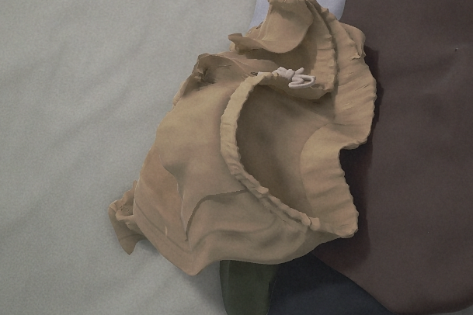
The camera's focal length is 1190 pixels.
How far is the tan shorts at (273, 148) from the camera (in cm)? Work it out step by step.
Actual size ≈ 25.4 cm
Edges: (201, 272), (347, 24)
Size in pixels = √((347 − 201)² + (272 − 24)²) = 288 px
Depth = focal length × actual size ÷ size in pixels = 1190 × 25.4 ÷ 288 = 105.0 cm
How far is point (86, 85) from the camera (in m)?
1.27
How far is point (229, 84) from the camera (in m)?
1.08
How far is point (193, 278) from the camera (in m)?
1.15
